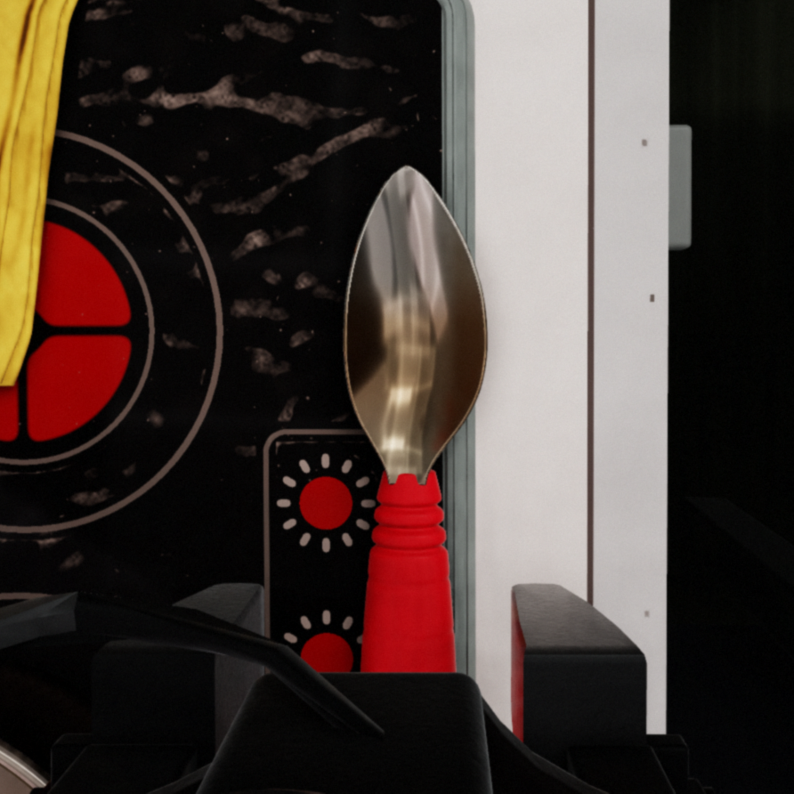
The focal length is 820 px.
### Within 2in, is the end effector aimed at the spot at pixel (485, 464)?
Yes.

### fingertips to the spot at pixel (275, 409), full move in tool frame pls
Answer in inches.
In the gripper's own frame, the offset from the fingertips to the spot at pixel (275, 409) is 1.1in to the left, 1.6in up and 1.2in forward.

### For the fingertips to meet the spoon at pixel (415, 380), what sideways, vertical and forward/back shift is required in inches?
0.2in to the right, 1.9in up and 1.0in forward from the fingertips.

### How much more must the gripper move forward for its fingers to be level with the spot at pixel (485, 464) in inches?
Roughly 1.3in ahead of the tips.

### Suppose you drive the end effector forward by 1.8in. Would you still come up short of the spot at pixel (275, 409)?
No.

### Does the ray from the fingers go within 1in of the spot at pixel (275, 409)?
No.

